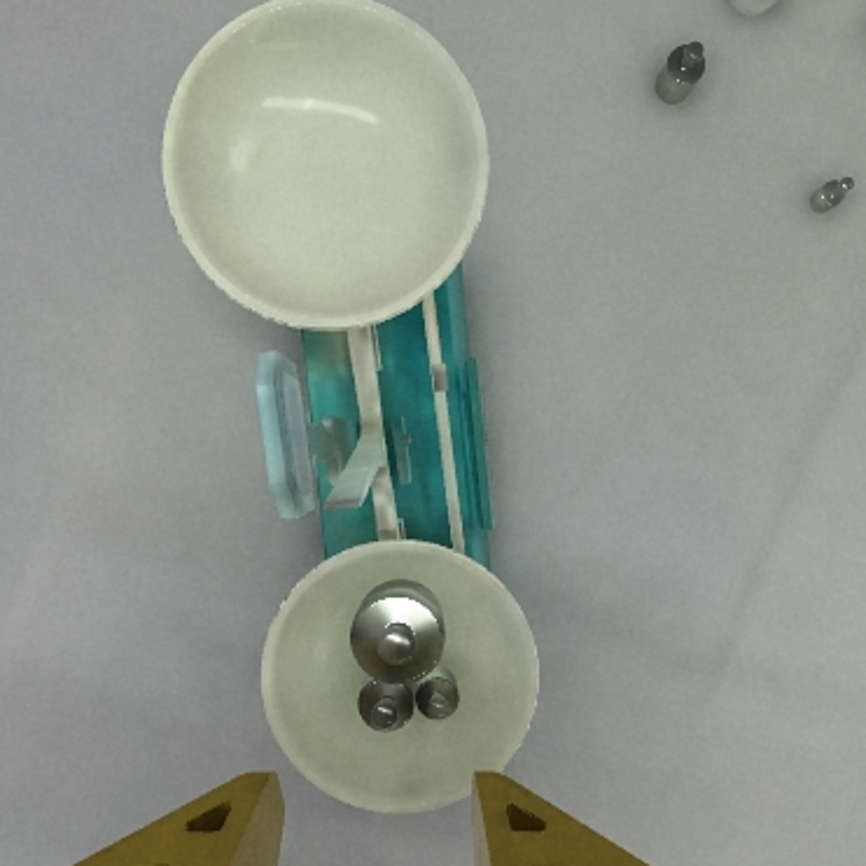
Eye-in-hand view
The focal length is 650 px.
The lateral move that lines the hand up with the small weight @ 689,61 is 4 inches to the right.
With respect to the gripper tips, the lateral displacement of pixel 108,127 is 4 inches to the left.
The approach depth from the fingertips to the small weight @ 689,61 is about 8 inches.
The axial distance from the jaws to the weight @ 435,694 is 2 inches.
